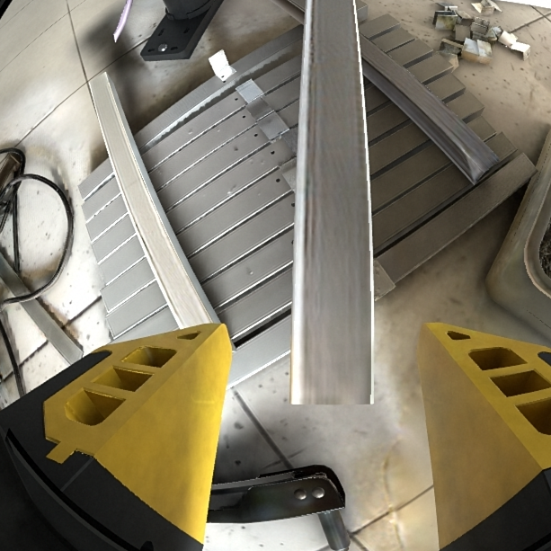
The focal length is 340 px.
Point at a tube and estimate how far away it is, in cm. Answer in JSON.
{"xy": [326, 362], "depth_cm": 9.0}
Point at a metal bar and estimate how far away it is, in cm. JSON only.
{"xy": [439, 187], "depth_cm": 26.4}
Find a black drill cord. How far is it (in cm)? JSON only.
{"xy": [60, 266], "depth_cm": 28.4}
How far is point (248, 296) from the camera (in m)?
0.25
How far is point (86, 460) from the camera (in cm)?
3.2
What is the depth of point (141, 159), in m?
0.29
